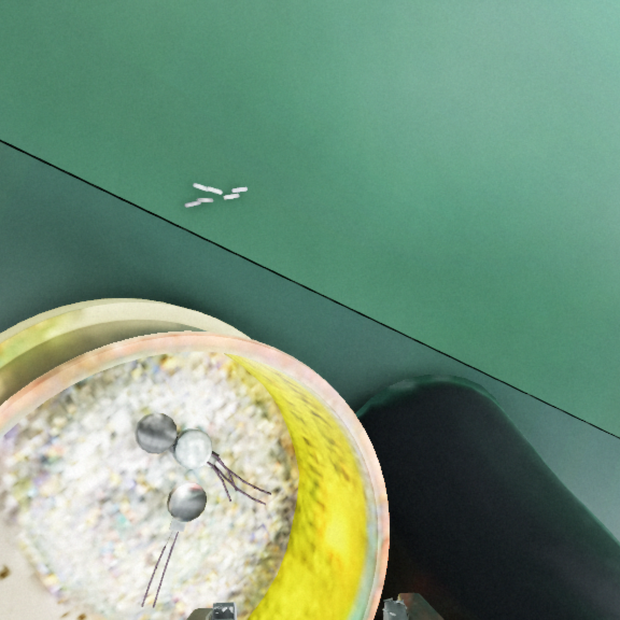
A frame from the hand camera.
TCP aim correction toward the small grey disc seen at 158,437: left 0.028 m, up 0.000 m
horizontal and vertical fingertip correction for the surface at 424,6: right 0.033 m, up 0.082 m
